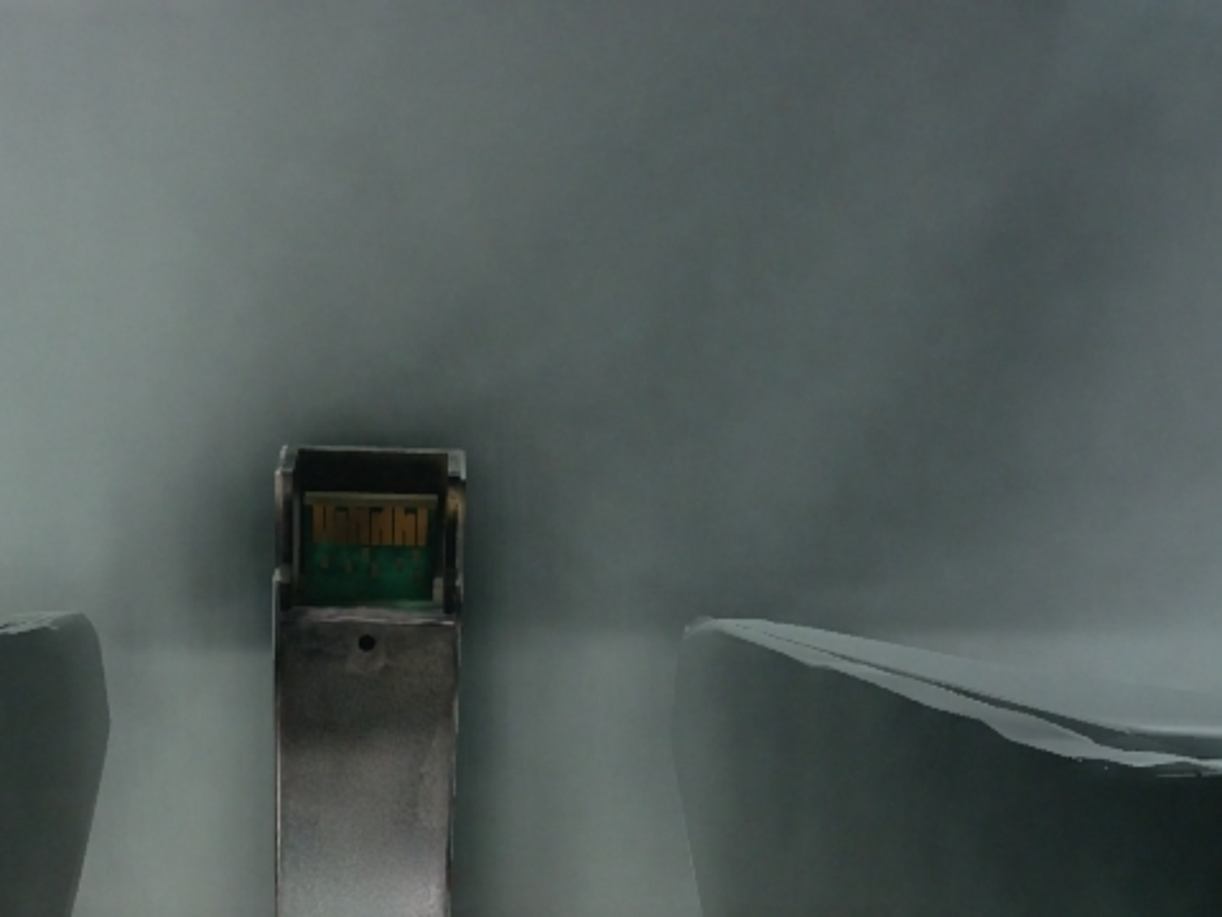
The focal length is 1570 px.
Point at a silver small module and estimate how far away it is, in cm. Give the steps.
Pixel: (375, 579)
Endpoints: (274, 680), (458, 684)
Size in pixels = sqrt((458 - 274)^2 + (684 - 680)^2) = 184 px
Real size: about 1.3 cm
Distance = focal length * real size / size in pixels = 1570 * 1.3 / 184 = 11.1 cm
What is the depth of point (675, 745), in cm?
11.0
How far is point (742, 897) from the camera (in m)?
0.090
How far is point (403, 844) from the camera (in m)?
0.117
